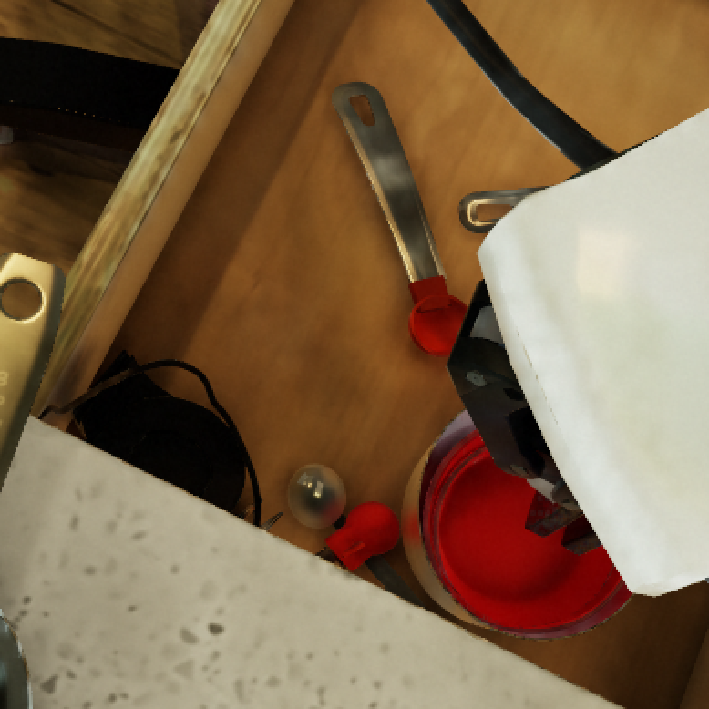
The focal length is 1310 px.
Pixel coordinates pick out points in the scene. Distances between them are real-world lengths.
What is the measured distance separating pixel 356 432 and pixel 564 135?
24.5cm

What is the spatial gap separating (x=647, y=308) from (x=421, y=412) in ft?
0.963

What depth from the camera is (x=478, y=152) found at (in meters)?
0.515

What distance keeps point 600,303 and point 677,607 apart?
32.0 centimetres

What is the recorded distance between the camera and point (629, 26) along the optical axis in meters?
0.542

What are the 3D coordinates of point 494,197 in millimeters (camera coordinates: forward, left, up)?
(505, -54, 60)

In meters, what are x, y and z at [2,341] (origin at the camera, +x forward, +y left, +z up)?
(0.278, 0.075, 0.003)

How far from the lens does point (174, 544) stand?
1.005 feet

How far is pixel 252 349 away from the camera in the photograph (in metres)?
0.478

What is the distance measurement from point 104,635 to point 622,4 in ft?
1.191

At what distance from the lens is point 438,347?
0.488 meters

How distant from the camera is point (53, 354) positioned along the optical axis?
377 mm

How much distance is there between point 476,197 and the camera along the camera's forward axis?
0.505m

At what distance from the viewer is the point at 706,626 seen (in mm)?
485
